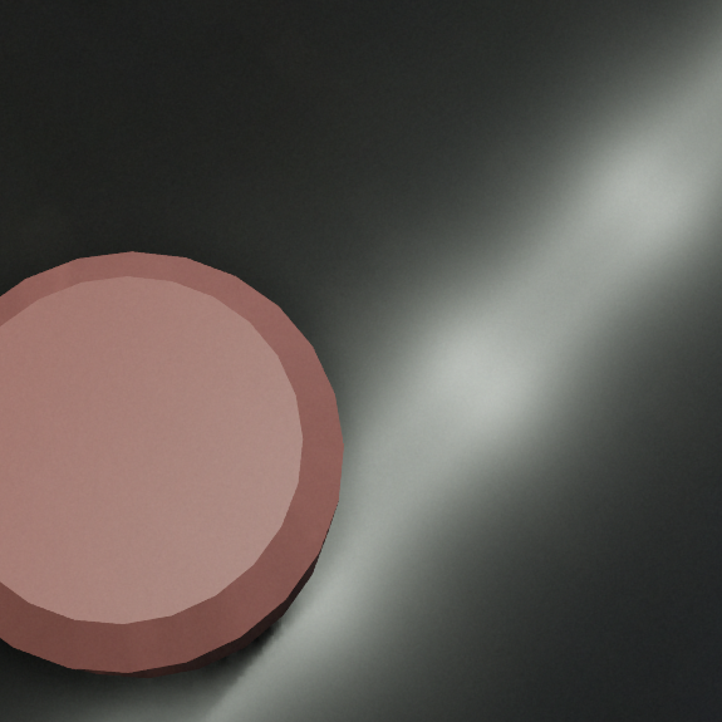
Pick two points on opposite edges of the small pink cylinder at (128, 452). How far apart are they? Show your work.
Physical size ≈ 4.9 cm
Opposite edges: (50, 661), (200, 262)
Size in the image = √((200 - 50)² + (661 - 262)²) = 426 px
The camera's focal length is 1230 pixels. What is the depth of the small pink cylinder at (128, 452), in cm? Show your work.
Distance = focal length · physical size / size in the image = 1230 · 4.9 / 426 = 14.1 cm
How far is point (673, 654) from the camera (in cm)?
17.4
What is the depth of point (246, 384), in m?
0.142
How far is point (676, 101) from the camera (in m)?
0.198
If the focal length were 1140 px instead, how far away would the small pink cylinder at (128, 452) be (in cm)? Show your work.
Distance = focal length · physical size / size in the image = 1140 · 4.9 / 426 = 13.1 cm
